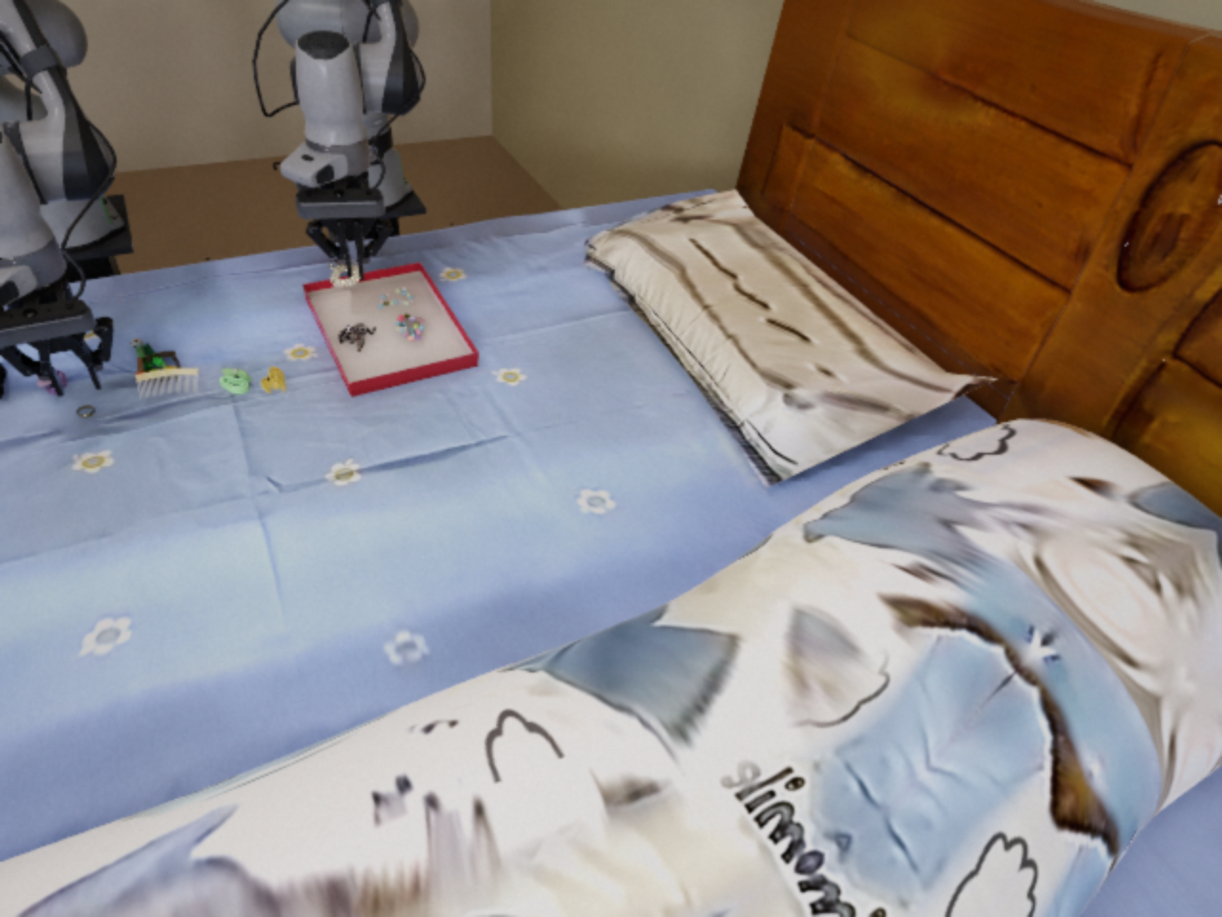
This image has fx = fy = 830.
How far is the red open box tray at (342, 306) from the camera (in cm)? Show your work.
Real size ≈ 22.2 cm
Edges: (324, 341), (452, 310)
Apparent size = √((452 - 324)² + (341 - 310)²) = 132 px
Distance from the camera = focal length · real size / apparent size = 830 · 22.2 / 132 = 139.6 cm
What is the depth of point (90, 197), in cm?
106.0
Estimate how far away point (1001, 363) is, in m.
1.316
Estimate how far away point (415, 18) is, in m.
1.522
